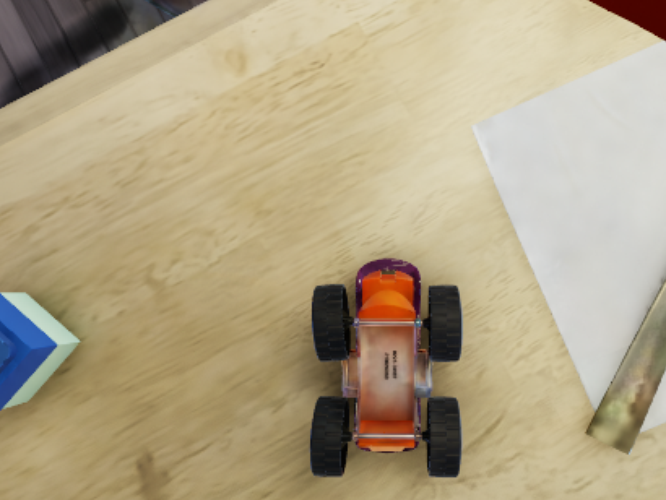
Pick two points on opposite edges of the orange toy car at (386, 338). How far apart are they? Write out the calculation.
Actual span ≈ 7.5 cm
Opposite edges: (386, 258), (386, 452)
Apparent span = 452 − 258 = 194 px
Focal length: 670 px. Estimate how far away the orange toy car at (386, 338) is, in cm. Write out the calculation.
Distance = focal length × actual span / apparent span = 670 × 7.5 / 194 = 25.9 cm
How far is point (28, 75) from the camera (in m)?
1.229
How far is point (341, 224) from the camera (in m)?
0.282
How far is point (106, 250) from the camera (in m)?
0.281
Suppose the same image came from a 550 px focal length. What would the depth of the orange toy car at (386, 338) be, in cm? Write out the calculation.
Distance = focal length × actual span / apparent span = 550 × 7.5 / 194 = 21.3 cm
